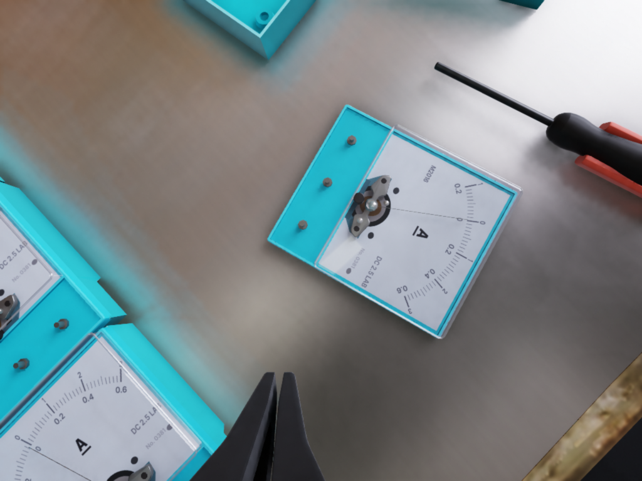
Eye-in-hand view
1. Which one is closer up, the spot at (301, 447) or the spot at (632, 407)?
the spot at (301, 447)
2. Looking at this photo, is the spot at (562, 130) or the spot at (289, 460) farther from where the picture was taken?
the spot at (562, 130)
3. what is distance of the spot at (167, 369) to the camera
(in inches) Round it.
~8 in
4. What is the distance between the screwdriver near (622, 148) and the spot at (301, 447), measured point to point? (in inches) Round it.
~9 in
5. Tell me the distance from the viewpoint to the screwdriver near (622, 148). (in inches) Round it.
~8 in
6. How far back from the lens is the spot at (24, 379)? (in inches) Round it.
~8 in
